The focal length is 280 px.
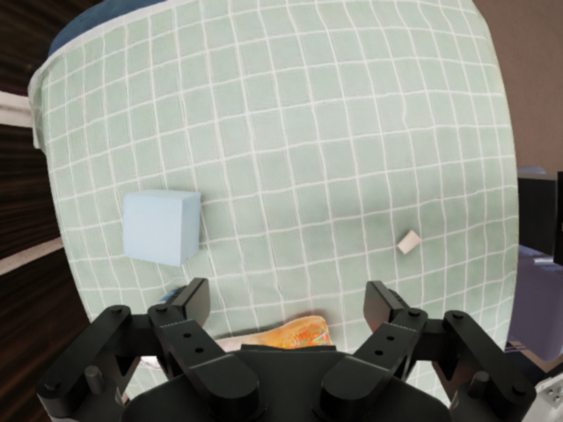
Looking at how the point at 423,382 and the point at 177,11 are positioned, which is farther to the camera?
the point at 423,382

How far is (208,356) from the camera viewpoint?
6.6cm

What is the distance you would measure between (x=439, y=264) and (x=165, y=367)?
358mm

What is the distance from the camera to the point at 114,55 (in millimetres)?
297

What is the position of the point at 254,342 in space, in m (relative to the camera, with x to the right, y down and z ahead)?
(-0.032, 0.158, 0.307)

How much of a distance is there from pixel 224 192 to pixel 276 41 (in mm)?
199

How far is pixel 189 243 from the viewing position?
29.2cm

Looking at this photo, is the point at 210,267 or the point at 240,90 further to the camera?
the point at 210,267

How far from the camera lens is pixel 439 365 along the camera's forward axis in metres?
0.087

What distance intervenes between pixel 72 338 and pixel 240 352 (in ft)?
2.602

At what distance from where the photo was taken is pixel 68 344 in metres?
0.524

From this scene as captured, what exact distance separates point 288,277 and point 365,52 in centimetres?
30.0

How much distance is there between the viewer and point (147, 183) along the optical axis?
322mm

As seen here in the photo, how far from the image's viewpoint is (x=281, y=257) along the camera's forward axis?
13.09 inches

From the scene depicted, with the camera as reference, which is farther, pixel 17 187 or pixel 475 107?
pixel 17 187

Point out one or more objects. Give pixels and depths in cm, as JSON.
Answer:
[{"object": "light blue cube", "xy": [170, 232], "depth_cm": 26.0}]

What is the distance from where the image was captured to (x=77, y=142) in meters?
0.313

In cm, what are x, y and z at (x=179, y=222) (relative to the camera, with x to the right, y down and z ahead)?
(-9.9, 1.2, 25.9)
